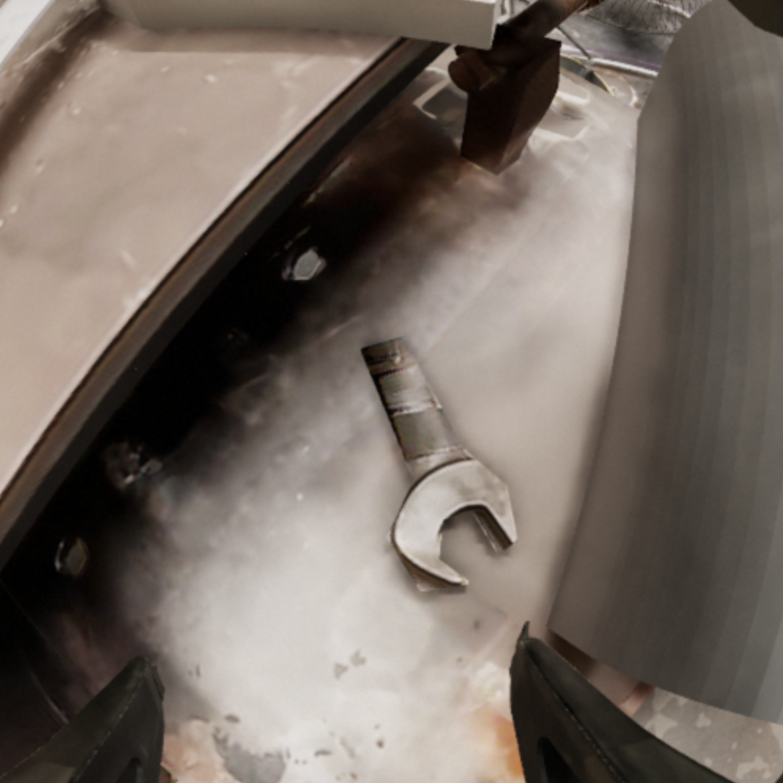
Query: In the wrist camera image, what side-to-side and up-down translation aligns the tool tip with point (x=695, y=261)? Answer in a sentence.
Result: Go 13.7 cm right and 6.4 cm up.
Query: From the jaws, how far left or right is the open-end wrench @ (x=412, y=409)? Tell me briefly.
Result: About 3.9 cm right, I think.
Query: Find the left/right offset of point (x=7, y=241) relative to the tips of the gripper. Tell me briefly.
Result: Estimate: 8.1 cm left.
Query: In the image seen by the wrist camera, must the arm shift upward or downward to aim at point (x=7, y=241)? Tell me briefly.
Result: Up, in its own frame.
